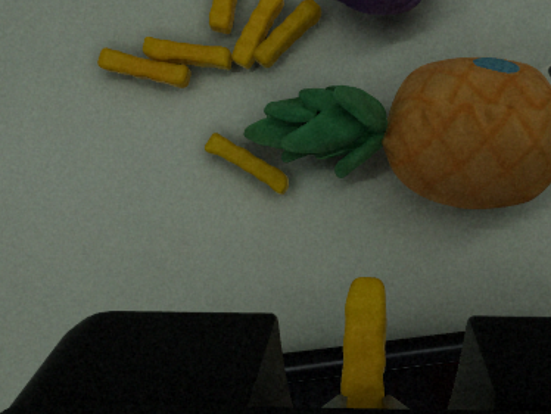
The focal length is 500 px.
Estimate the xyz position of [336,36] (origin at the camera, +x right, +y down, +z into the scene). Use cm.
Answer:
(3.9, -10.9, 30.7)

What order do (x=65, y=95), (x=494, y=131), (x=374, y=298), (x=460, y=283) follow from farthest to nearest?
(x=65, y=95) → (x=460, y=283) → (x=494, y=131) → (x=374, y=298)

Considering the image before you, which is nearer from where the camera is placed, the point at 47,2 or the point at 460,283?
the point at 460,283

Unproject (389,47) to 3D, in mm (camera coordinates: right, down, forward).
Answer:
(73, -102, 304)

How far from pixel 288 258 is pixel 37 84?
18.4 cm

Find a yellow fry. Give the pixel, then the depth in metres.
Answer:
[364, 316], 0.159 metres

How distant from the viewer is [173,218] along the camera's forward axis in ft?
1.032

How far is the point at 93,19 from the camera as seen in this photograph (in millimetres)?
321

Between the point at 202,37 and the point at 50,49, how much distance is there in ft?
0.299

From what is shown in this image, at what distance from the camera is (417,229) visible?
30.2 cm

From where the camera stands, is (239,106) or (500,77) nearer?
(500,77)

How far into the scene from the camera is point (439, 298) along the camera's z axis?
0.985 ft

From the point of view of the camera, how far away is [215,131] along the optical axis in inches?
12.32

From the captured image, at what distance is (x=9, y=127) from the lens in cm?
32.4

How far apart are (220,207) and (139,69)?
3.71 inches

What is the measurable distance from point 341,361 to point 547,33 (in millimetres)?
241

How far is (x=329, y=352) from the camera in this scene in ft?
0.909

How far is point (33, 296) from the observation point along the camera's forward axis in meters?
0.321
